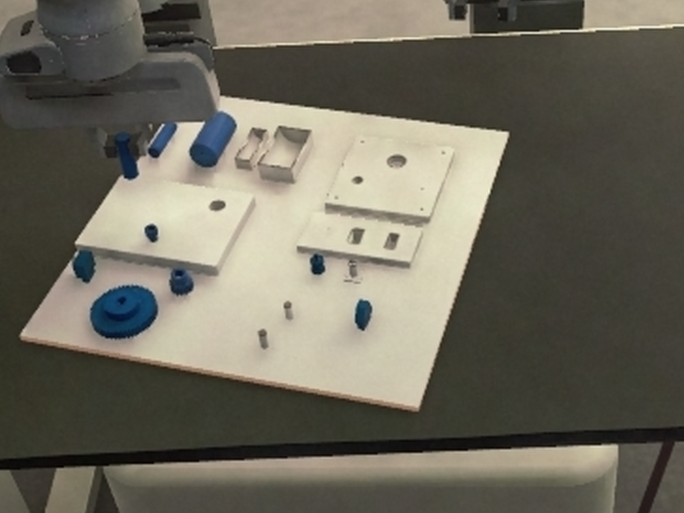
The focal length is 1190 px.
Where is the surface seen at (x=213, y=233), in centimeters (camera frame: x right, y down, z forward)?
(-12.6, -2.3, 118.9)

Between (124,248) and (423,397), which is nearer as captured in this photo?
(423,397)

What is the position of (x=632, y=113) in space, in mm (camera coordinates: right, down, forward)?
(322, -158, 1292)

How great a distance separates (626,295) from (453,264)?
167mm

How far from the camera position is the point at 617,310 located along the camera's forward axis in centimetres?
109.0

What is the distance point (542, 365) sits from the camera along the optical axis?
1054 mm

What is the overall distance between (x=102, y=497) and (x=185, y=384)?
1.03 metres

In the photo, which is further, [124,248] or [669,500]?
[669,500]

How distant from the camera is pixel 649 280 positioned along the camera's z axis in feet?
3.65

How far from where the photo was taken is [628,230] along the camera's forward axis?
1.16 metres

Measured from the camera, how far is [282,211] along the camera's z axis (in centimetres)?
122.3

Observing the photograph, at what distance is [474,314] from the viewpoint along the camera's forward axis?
1.10 meters

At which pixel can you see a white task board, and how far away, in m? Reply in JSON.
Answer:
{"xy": [245, 307], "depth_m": 1.133}

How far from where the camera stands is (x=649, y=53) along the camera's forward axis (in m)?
1.37

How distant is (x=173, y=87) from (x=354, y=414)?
1.130 feet

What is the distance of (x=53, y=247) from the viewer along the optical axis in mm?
1229

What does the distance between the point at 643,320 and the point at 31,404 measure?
556mm
